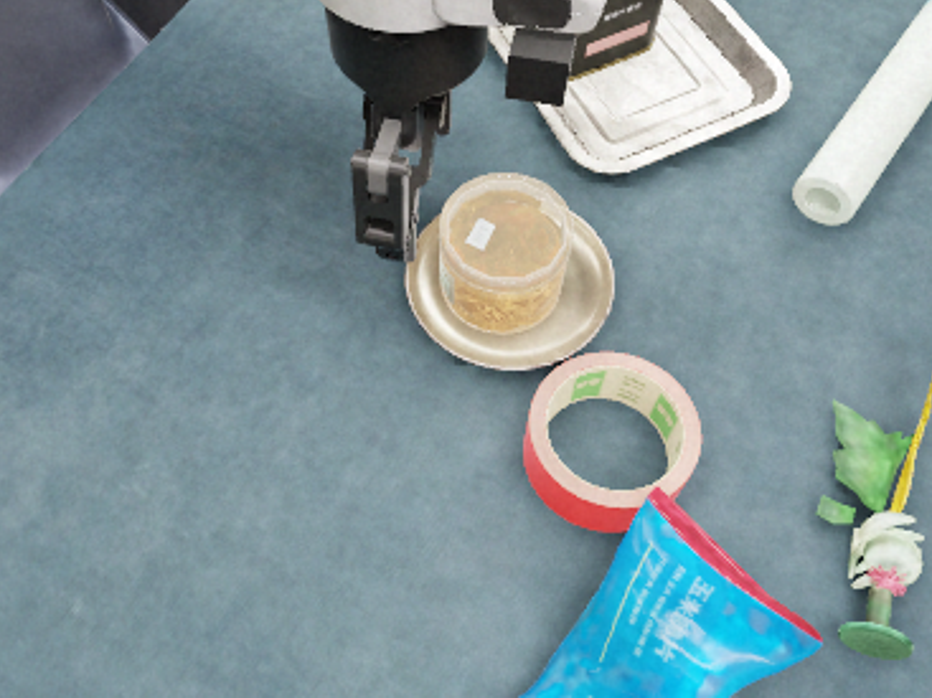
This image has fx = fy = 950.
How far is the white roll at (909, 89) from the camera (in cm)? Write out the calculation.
Real span ≈ 4.3 cm
Edges: (878, 68), (928, 103)
Span in the image = √((928 − 878)² + (103 − 68)²) = 61 px
Depth = focal length × real span ÷ span in the image = 950 × 4.3 ÷ 61 = 67.0 cm
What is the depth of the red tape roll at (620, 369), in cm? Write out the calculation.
Real span ≈ 10.7 cm
Edges: (569, 522), (648, 362)
Span in the image = √((648 − 569)² + (522 − 362)²) = 178 px
Depth = focal length × real span ÷ span in the image = 950 × 10.7 ÷ 178 = 57.1 cm
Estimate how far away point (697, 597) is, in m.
0.491
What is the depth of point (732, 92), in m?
0.735
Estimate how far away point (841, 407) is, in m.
0.606
